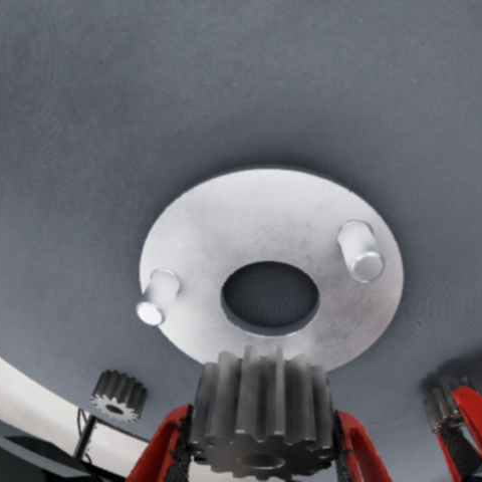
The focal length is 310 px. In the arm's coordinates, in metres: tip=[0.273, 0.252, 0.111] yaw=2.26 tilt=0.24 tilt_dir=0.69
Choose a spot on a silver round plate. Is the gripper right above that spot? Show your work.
Silver round plate: pixel (177, 272)
Where the gripper would land: (269, 303)
Offset right in the picture ≈ -0.044 m
Offset up in the picture ≈ 0.026 m
Picture right, in the arm's axes = (cos(yaw), sin(yaw)) = (cos(2.26), sin(2.26)) = (-0.636, 0.772)
Picture up, in the arm's axes = (-sin(yaw), cos(yaw)) = (-0.772, -0.636)
Move = offset right × picture right + offset up × picture up = -0.044 × (-0.636, 0.772) + 0.026 × (-0.772, -0.636) = (0.008, -0.051) m
New position = tip + move = (0.273, 0.252) + (0.008, -0.051) = (0.281, 0.201) m
Distance to move = √(0.008² + (-0.051)²) = 0.052 m
Lined up (within 0.02 m)? 0.052 ≥ 0.02, so no
